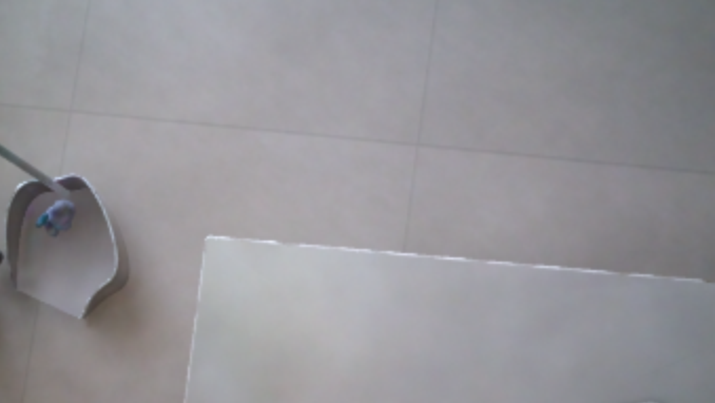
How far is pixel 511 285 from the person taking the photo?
331.7 centimetres

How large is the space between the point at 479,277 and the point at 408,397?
26.8 cm

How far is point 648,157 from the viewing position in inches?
149.03

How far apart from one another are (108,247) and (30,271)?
18.5 centimetres

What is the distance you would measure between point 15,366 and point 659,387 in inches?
57.25

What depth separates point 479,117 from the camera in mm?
3852

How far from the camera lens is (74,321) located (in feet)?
12.633

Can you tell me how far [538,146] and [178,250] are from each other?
828mm

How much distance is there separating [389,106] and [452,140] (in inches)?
6.39

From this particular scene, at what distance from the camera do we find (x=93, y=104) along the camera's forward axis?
3968mm

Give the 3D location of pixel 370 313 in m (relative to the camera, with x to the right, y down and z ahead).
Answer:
(0.024, 0.215, 3.337)

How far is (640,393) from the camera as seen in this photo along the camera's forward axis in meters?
3.240

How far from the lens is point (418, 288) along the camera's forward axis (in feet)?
10.951

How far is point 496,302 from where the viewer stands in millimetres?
3313

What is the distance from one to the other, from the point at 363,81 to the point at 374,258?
0.661 m

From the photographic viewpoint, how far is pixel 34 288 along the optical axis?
3.876 m

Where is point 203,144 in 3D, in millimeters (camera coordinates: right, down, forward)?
(-346, -128, 3913)

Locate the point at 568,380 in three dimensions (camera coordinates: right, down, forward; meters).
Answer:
(0.396, 0.337, 3.261)
